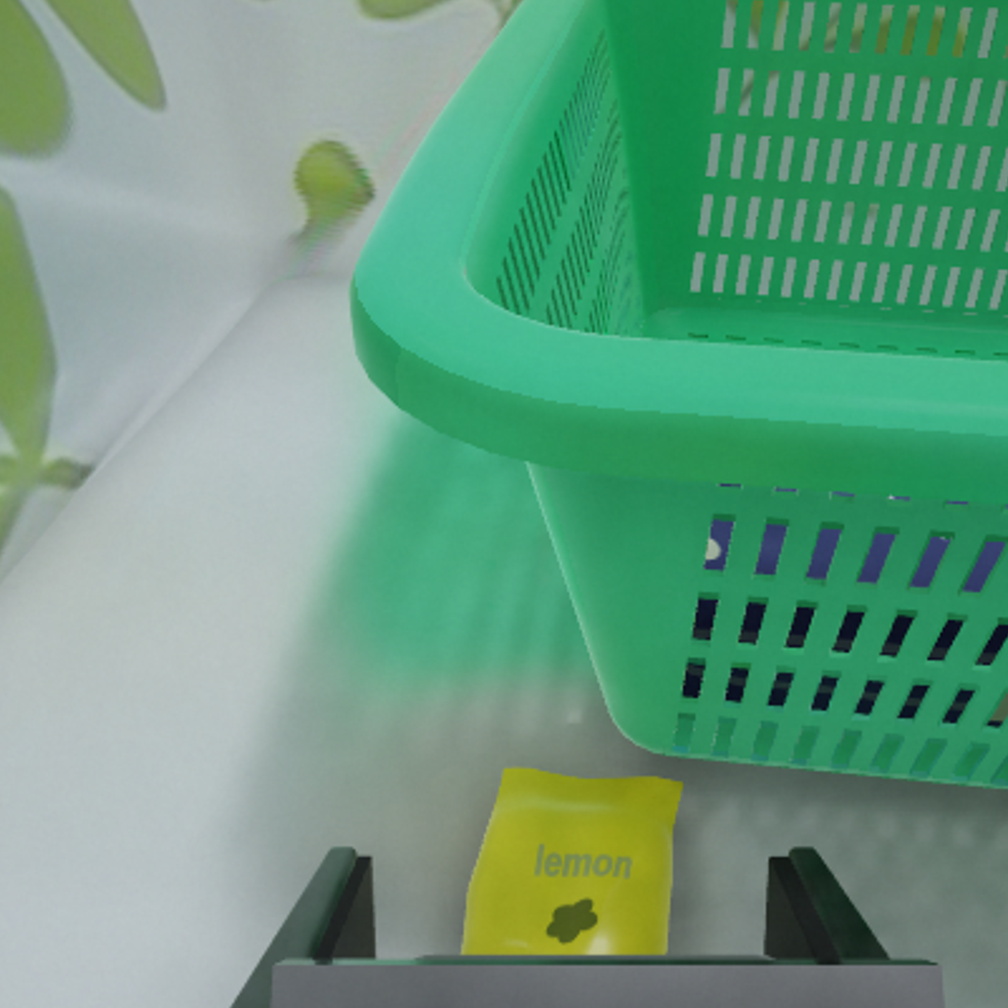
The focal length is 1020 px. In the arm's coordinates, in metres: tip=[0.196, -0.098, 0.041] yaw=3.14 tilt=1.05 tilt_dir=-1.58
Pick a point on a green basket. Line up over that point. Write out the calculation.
Green basket: pixel (510, 175)
Where the gripper would land: (571, 976)
Offset right in the picture ~ -0.011 m
Offset up in the picture ~ 0.099 m
Picture right, in the arm's axes = (cos(yaw), sin(yaw)) = (cos(3.14), sin(3.14)) = (-1.000, 0.002)
Picture up, in the arm's axes = (-sin(yaw), cos(yaw)) = (-0.002, -1.000)
Move = offset right * picture right + offset up * picture up = -0.011 * (-1.000, 0.002) + 0.099 * (-0.002, -1.000) = (0.011, -0.099) m
New position = tip + move = (0.196, -0.098) + (0.011, -0.099) = (0.207, -0.197) m
Length of the move = sqrt(0.011**2 + (-0.099)**2) = 0.100 m
Lined up before the move (within 0.02 m)? 0.100 >= 0.02, so no
